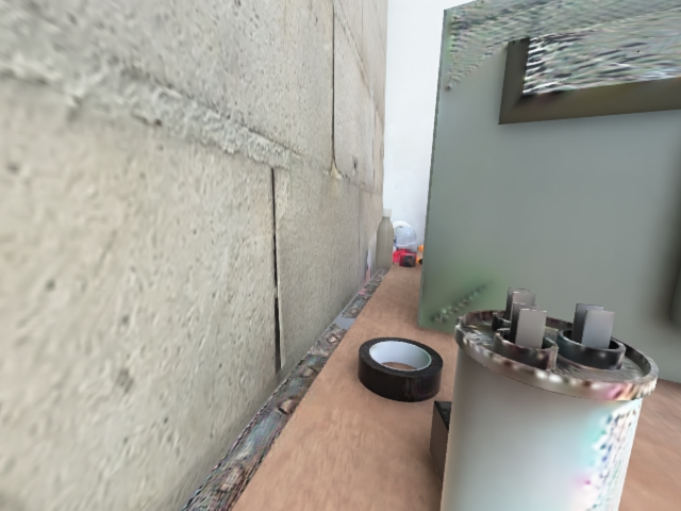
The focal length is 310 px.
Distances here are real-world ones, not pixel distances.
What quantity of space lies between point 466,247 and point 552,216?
0.070m

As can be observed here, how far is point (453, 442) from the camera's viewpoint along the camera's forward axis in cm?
9.7

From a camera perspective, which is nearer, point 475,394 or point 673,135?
point 475,394

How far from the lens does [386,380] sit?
0.203 metres

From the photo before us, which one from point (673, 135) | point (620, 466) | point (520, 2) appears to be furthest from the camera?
point (520, 2)

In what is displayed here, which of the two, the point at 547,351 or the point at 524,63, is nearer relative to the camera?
the point at 547,351

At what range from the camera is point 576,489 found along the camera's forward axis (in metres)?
0.074

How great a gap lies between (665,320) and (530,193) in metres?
0.133

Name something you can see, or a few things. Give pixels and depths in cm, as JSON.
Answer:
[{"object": "silver round capacitor", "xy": [526, 423], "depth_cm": 7.6}, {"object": "small bottle", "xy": [381, 262], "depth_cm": 62.9}, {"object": "black tape roll", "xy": [430, 369], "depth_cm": 21.0}]

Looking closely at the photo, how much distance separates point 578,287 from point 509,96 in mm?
167

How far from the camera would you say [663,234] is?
0.756 feet

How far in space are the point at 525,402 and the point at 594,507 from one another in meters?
0.029

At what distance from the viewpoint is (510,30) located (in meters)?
0.257

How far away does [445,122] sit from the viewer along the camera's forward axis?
11.32 inches

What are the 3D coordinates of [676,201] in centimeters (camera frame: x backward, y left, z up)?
(-22.5, -24.0, 3.8)

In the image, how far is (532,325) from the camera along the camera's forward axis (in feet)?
0.266

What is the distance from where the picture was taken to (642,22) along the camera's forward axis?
8.02 inches

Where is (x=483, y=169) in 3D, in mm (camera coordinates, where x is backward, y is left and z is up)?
(-278, -131, 77)
